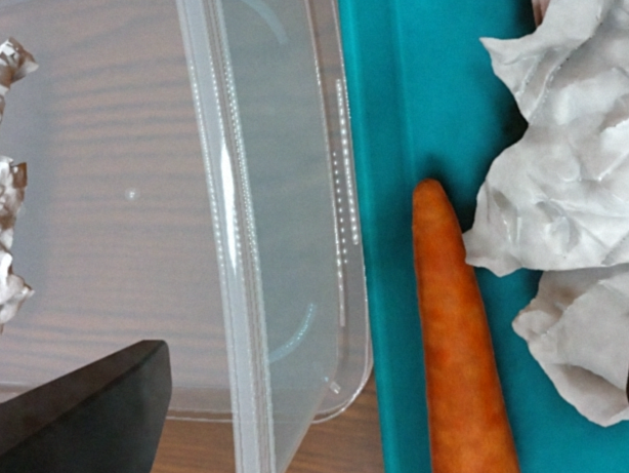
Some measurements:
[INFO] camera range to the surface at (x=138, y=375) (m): 0.09
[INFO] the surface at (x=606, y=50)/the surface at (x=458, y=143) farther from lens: surface at (x=458, y=143)
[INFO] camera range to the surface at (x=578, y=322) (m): 0.19
